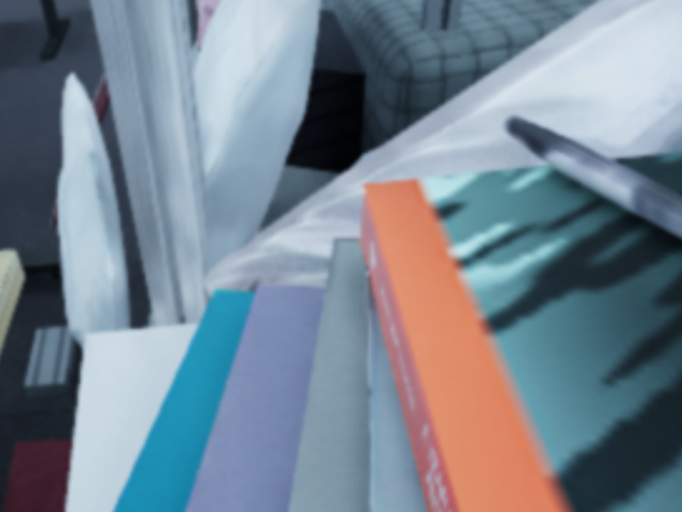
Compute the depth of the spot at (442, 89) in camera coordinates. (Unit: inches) 25 inches.
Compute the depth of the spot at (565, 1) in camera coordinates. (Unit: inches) 27 inches.
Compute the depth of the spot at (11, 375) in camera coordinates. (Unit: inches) 52 inches.
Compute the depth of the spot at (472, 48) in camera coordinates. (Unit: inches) 25 inches.
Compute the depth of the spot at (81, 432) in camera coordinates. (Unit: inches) 13 inches.
